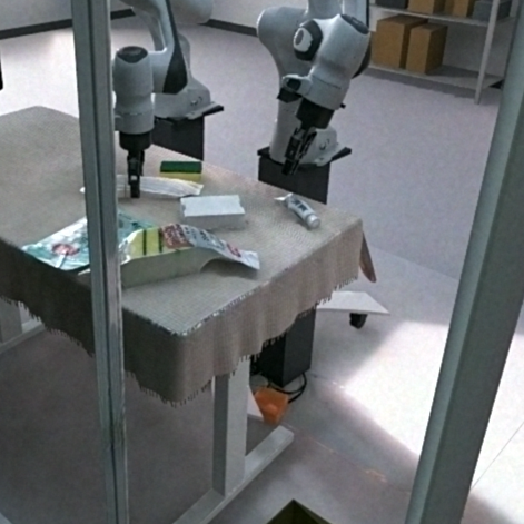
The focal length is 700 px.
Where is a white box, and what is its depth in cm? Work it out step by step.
Pixel: (206, 214)
Opposite edges: (180, 213), (244, 211)
Span in pixels = sqrt((244 - 180)**2 + (213 - 211)**2) = 64 px
True span ~ 14.3 cm
Depth = focal length * true span / span in pixels = 700 * 14.3 / 64 = 156.4 cm
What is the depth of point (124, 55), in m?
1.51
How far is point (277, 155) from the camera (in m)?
1.87
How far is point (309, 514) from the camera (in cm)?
138.8
